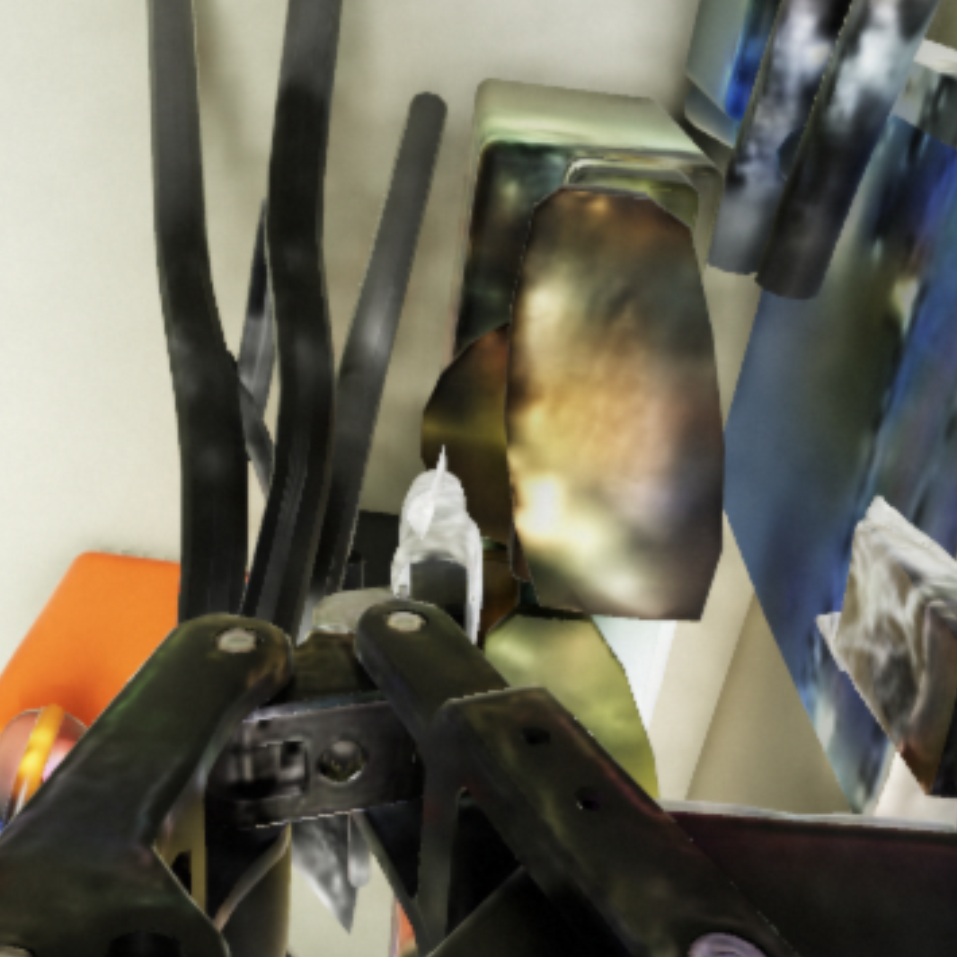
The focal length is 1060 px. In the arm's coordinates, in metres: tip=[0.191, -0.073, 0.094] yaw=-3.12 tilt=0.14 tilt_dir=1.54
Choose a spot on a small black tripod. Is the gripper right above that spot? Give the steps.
Small black tripod: pixel (314, 529)
Where the gripper would land: (610, 413)
Offset right in the picture: about -0.056 m
Offset up in the picture: about -0.006 m
Picture right, in the arm's axes = (cos(yaw), sin(yaw)) = (cos(-3.12), sin(-3.12)) = (-1.000, -0.022)
Picture up, in the arm's axes = (-sin(yaw), cos(yaw)) = (0.022, -1.000)
Move = offset right * picture right + offset up * picture up = -0.056 * (-1.000, -0.022) + (-0.006) * (0.022, -1.000) = (0.056, 0.007) m
Target = tip + move = (0.191, -0.073) + (0.056, 0.007) = (0.247, -0.066) m
Distance to move = sqrt(0.056^2 + 0.007^2) = 0.056 m
Lined up (within 0.02 m)? 0.056 >= 0.02, so no
